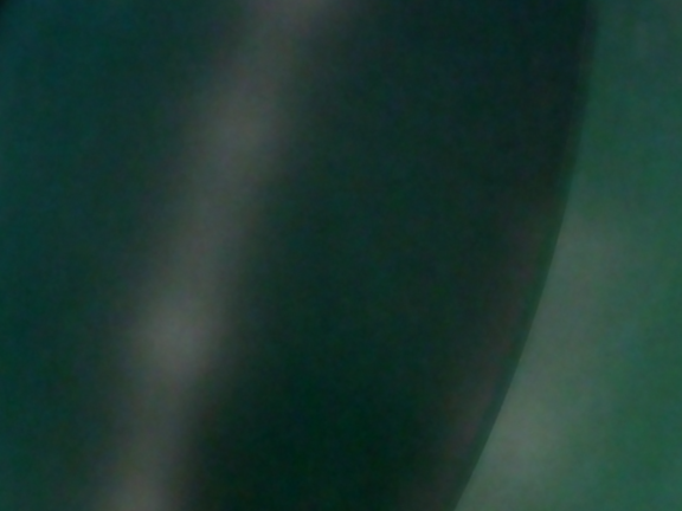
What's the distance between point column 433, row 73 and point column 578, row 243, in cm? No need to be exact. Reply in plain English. ~7cm
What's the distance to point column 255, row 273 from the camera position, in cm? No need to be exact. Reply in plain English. About 12cm.
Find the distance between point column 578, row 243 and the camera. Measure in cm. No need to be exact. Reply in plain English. Roughly 12cm from the viewpoint.
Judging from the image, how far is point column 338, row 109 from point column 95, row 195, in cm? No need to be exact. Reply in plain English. About 8cm.
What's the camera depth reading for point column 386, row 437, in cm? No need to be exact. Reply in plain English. The camera is 12cm from point column 386, row 437.
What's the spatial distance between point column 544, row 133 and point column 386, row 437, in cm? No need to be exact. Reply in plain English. That's roughly 10cm.
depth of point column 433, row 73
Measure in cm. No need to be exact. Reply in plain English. It's about 12cm away.
